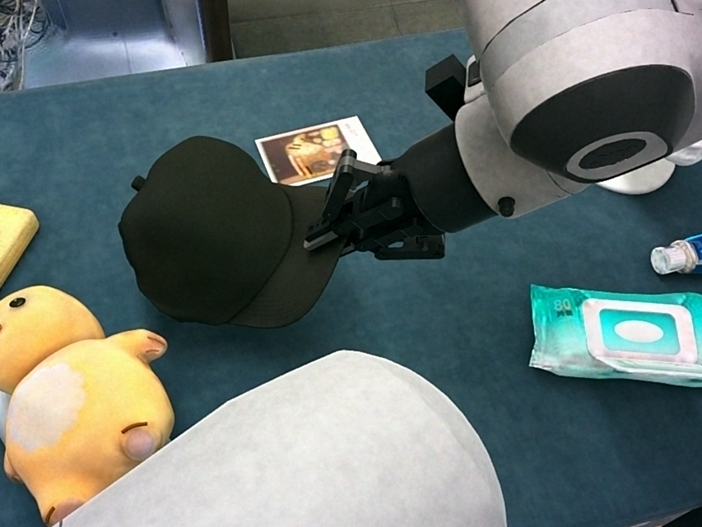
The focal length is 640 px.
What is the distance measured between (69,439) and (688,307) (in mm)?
579

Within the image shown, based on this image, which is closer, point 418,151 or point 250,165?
point 418,151

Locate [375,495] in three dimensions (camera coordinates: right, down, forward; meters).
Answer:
(0.007, 0.065, 0.182)

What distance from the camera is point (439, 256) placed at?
540 mm

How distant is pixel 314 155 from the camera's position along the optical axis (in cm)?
81.3

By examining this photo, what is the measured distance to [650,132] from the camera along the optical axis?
30.8 cm

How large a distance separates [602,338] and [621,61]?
0.398 meters

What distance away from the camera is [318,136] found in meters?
0.833

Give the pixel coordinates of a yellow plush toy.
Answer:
(67, 403)

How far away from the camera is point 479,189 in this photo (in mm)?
432

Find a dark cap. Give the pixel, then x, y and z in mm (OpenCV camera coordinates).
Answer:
(253,251), at (-86, -11, 567)

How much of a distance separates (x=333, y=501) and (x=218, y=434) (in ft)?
0.145

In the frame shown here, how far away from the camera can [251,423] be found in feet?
0.648

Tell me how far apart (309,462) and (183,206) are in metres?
0.390

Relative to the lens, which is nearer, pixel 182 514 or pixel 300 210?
pixel 182 514

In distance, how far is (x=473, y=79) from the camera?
18.59 inches

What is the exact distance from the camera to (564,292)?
660mm

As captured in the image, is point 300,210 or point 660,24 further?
point 300,210

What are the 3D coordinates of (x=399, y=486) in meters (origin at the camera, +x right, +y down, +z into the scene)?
(0.014, 0.064, 0.186)
